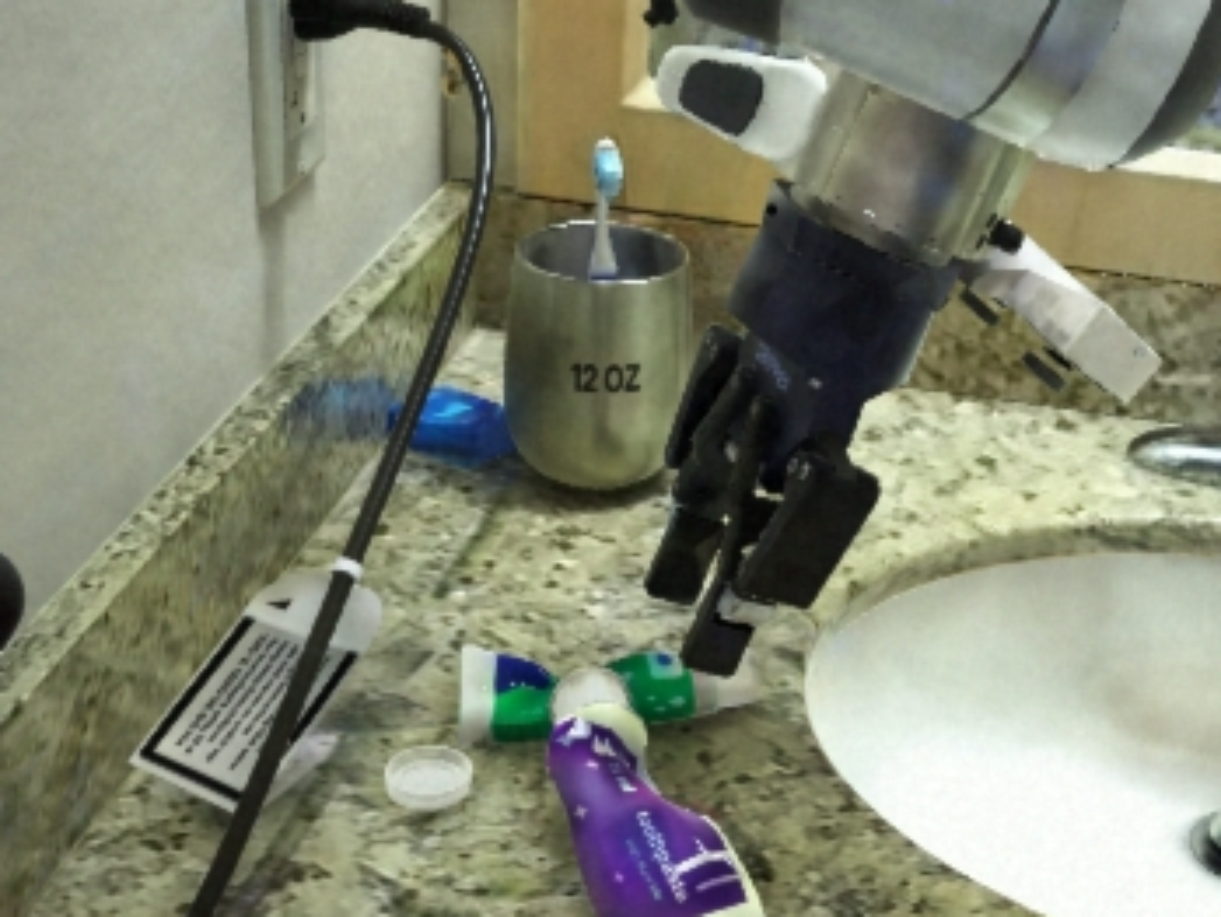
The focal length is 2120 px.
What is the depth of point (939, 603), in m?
1.021
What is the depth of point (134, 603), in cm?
75.2
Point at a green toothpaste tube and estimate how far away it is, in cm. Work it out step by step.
Location: (491, 680)
Edge pixels: (506, 741), (511, 658)
Span in the image = √((511 − 506)² + (741 − 658)²) = 83 px
Physical span ≈ 3.3 cm
Depth = focal length × physical span ÷ span in the image = 2120 × 3.3 ÷ 83 = 84.3 cm
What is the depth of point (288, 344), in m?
0.925
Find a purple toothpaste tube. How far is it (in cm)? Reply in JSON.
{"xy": [655, 873], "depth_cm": 72.5}
